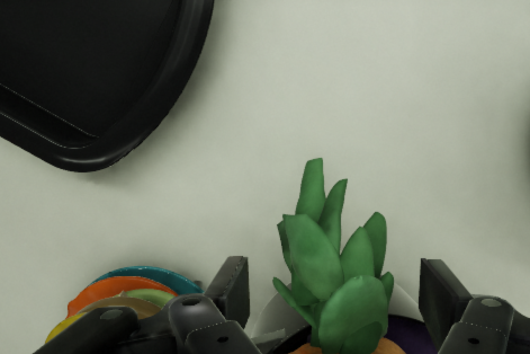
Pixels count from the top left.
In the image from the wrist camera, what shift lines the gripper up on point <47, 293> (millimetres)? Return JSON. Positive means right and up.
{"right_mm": -180, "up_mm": -47}

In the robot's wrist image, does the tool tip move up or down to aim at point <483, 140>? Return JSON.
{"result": "up"}

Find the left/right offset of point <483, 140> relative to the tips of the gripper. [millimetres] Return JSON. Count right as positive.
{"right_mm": 90}

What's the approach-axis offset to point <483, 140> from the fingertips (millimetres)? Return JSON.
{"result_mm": 89}

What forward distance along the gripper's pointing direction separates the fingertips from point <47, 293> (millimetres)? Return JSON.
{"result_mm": 91}

